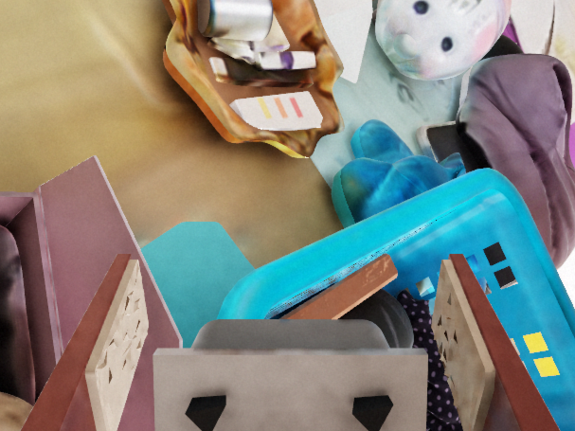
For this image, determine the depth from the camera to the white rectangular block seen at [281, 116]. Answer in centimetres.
about 39.6 cm
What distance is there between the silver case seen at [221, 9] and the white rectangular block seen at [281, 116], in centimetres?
about 7.7 cm
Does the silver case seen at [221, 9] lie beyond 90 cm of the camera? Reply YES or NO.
NO
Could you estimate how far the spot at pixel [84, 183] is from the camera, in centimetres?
about 21.6 cm
